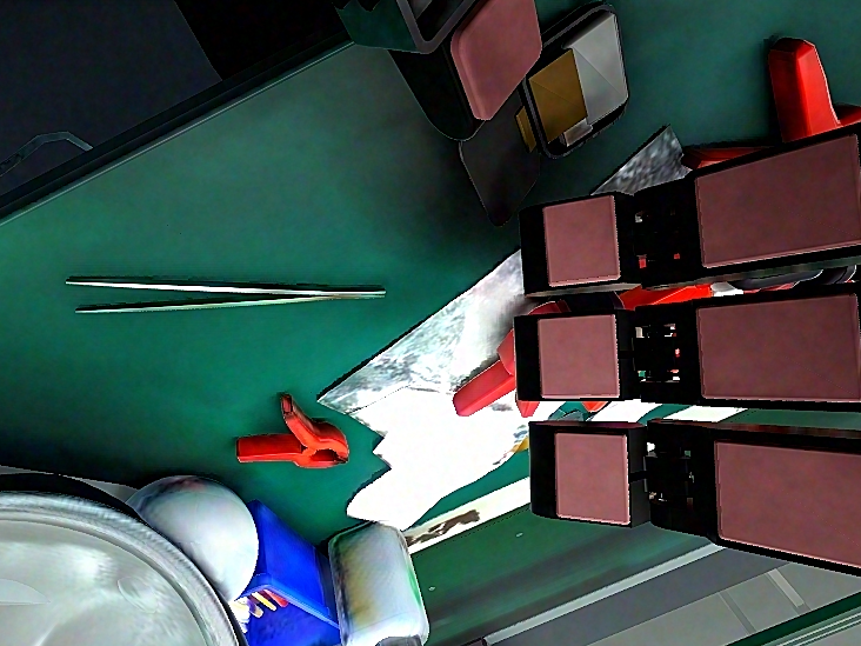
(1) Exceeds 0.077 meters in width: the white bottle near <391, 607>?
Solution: no
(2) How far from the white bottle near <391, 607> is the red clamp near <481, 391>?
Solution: 0.155 meters
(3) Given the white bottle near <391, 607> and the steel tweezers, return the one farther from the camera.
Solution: the white bottle
